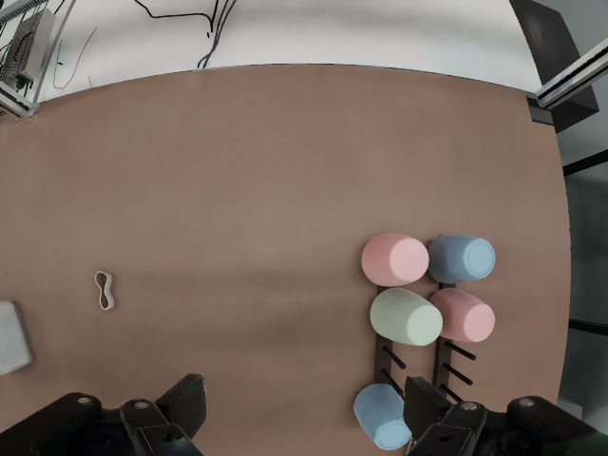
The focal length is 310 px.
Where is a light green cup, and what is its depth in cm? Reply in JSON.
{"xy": [395, 324], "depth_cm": 37.9}
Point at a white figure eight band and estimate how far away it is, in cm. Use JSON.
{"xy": [106, 290], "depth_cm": 46.2}
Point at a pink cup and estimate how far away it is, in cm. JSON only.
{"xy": [407, 262], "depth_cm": 36.5}
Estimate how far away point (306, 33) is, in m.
0.539
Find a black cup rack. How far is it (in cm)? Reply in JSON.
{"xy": [444, 376], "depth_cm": 45.1}
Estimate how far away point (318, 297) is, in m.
0.479
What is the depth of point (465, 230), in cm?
49.3
